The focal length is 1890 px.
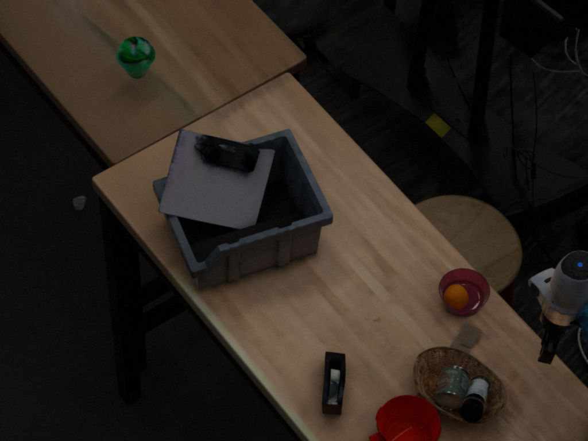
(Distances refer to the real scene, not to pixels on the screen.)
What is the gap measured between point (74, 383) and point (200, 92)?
1112 mm

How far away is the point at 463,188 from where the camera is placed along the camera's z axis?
19.283 ft

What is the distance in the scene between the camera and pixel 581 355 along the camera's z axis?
5.515 meters

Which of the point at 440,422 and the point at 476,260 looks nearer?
the point at 440,422

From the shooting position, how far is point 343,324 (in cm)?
435.5

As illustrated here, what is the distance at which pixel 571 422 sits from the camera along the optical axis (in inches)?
165.87

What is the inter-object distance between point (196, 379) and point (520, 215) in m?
1.062

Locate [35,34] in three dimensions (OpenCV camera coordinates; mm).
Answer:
(-665, -478, 4855)

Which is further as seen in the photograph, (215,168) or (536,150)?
(536,150)

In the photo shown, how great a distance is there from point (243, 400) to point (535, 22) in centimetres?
135.3

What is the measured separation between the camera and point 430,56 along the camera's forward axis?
5.884 meters

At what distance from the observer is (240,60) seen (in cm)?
481.9

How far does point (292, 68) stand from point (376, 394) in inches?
38.92

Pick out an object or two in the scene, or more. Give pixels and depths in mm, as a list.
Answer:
- grey plastic bin [233, 265]: 4352 mm
- seasoning bottle [478, 387]: 4175 mm
- black tape dispenser [332, 365]: 4245 mm
- flat rectangular panel [231, 185]: 4441 mm
- brown wicker basket [494, 413]: 4182 mm

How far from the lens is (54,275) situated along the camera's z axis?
5.650 metres

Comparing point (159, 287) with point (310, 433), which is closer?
point (310, 433)

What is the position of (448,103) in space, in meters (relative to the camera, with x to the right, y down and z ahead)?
(0.472, -0.359, 5.774)

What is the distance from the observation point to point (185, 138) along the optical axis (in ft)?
14.323
